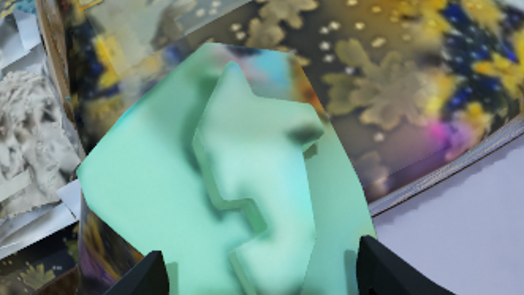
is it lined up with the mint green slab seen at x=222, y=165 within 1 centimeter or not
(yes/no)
No.
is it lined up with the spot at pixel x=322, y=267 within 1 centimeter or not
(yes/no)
No.
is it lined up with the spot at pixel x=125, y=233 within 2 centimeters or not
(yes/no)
No.
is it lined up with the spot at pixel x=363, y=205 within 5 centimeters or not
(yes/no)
Yes.
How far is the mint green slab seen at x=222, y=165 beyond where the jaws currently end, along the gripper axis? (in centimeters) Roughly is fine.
~2 centimeters.
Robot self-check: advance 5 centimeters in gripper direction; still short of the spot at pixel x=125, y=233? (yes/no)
No.
